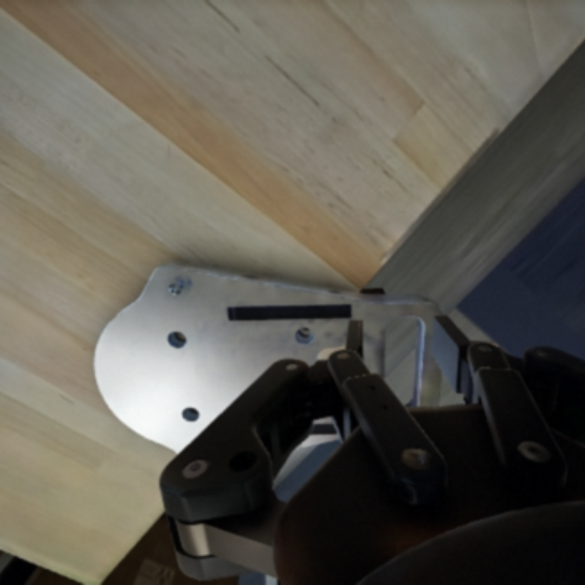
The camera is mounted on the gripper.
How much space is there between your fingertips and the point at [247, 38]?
21.6 centimeters

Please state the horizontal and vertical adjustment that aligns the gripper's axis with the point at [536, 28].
10.4 centimeters to the right; 17.6 centimeters up

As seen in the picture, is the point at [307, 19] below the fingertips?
no

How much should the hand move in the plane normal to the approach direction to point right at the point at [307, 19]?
5.0 centimeters to the left; 17.8 centimeters up

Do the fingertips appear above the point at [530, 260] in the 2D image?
no

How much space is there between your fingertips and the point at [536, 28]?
23.2 centimeters

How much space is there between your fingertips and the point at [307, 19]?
21.2 centimeters

